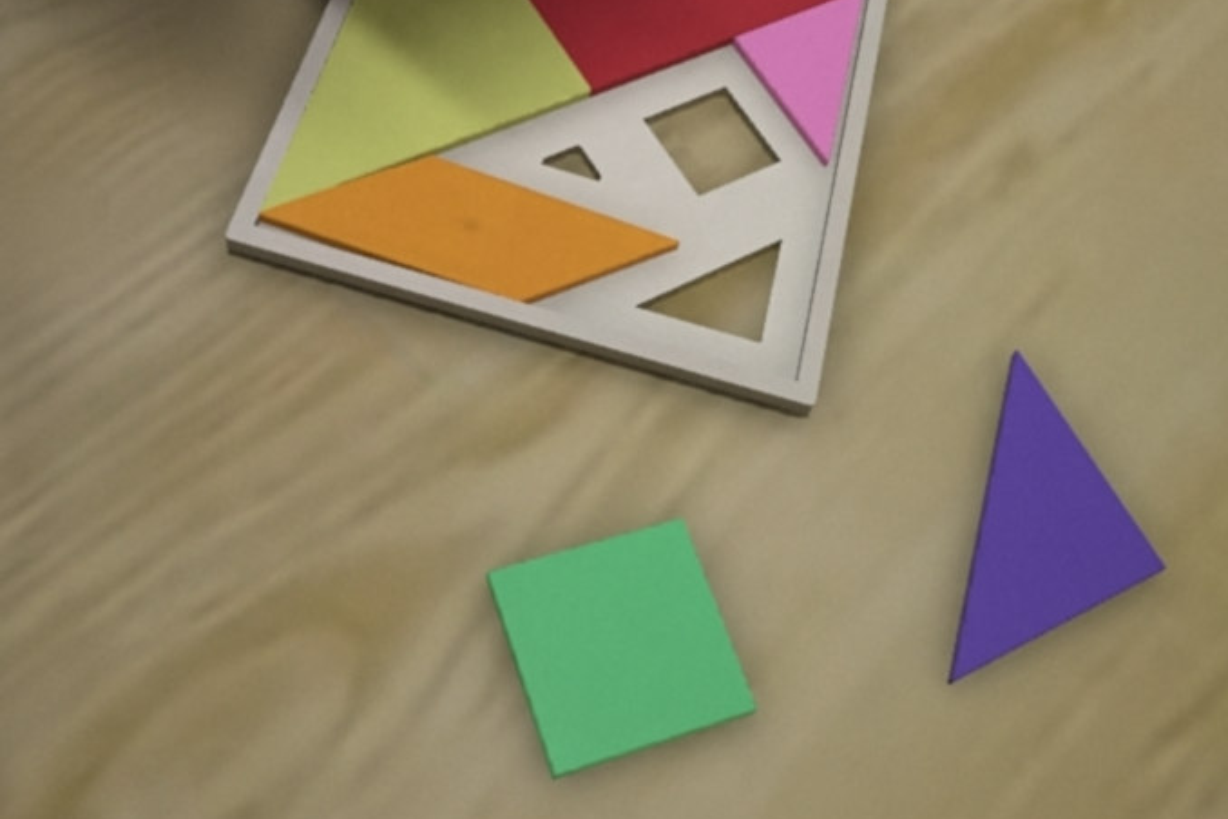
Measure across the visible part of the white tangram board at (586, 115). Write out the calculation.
Physical span ≈ 12.6 cm
Edges: (313, 37), (852, 192)
Span in the image = √((852 - 313)² + (192 - 37)²) = 561 px
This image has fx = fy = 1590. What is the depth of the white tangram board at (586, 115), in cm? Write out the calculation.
Distance from the camera = focal length × physical span / span in the image = 1590 × 12.6 / 561 = 35.7 cm
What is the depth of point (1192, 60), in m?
0.420
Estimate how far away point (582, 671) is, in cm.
29.8
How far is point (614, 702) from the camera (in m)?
0.297
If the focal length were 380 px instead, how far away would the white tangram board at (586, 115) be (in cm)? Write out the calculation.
Distance from the camera = focal length × physical span / span in the image = 380 × 12.6 / 561 = 8.5 cm
